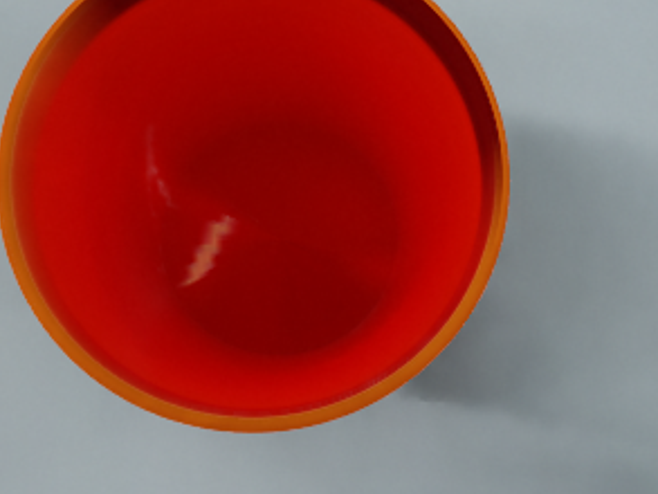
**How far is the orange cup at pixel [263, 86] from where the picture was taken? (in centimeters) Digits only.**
16.4

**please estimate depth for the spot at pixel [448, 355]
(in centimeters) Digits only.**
18.6

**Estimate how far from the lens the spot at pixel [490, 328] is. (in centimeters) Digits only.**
18.7

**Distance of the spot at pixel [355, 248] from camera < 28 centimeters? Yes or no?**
Yes.

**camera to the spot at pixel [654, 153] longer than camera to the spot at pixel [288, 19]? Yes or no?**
Yes.

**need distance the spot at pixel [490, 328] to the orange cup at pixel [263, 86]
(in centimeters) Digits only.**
7.4

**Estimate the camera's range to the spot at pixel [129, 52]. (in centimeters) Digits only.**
13.0

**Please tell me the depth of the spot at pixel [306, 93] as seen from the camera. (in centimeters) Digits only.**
16.6

